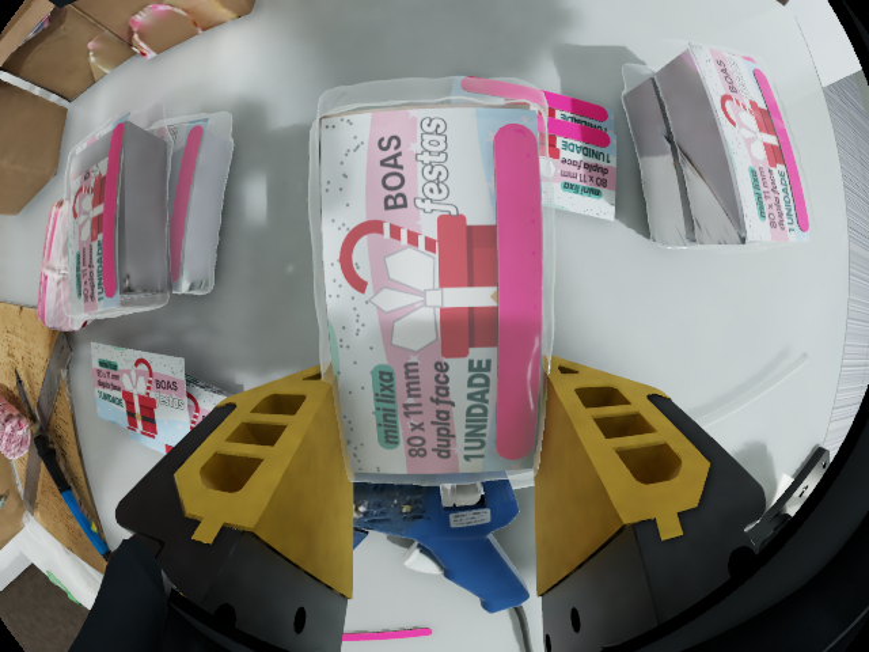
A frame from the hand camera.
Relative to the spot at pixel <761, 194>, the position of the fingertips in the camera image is lower.
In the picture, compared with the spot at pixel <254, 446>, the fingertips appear higher.
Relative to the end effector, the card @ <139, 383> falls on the left.
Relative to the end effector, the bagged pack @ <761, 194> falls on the right.
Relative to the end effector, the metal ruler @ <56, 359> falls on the left.
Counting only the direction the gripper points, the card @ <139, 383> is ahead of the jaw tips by 2.9 cm.
